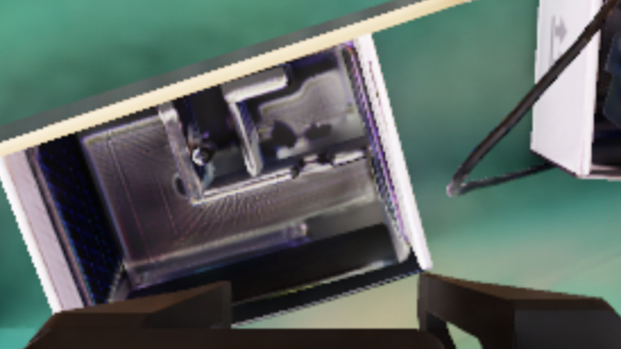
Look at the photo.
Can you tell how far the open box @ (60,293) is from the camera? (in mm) 275 millimeters
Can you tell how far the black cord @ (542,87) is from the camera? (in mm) 191 millimeters
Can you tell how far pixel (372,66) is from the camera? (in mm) 246 millimeters
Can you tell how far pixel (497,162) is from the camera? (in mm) 316 millimeters
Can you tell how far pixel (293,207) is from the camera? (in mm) 319 millimeters
